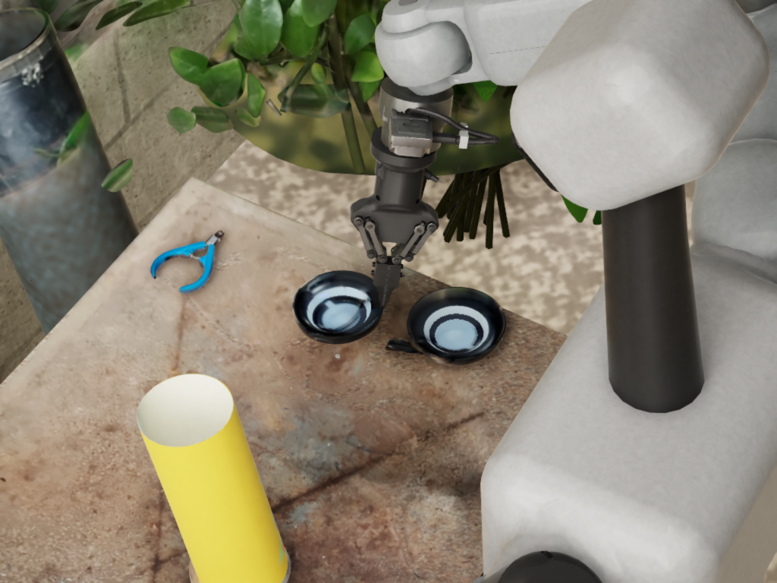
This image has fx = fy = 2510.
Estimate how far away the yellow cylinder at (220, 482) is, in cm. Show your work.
Physical span ≈ 8.9 cm
Edges: (167, 500), (257, 470)
Span in the image = √((257 - 167)² + (500 - 470)²) = 95 px
Distance from the camera = focal length · physical span / span in the image = 2510 · 8.9 / 95 = 235.1 cm
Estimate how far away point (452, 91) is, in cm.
256.5
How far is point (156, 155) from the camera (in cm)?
384.3
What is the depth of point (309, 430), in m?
2.632
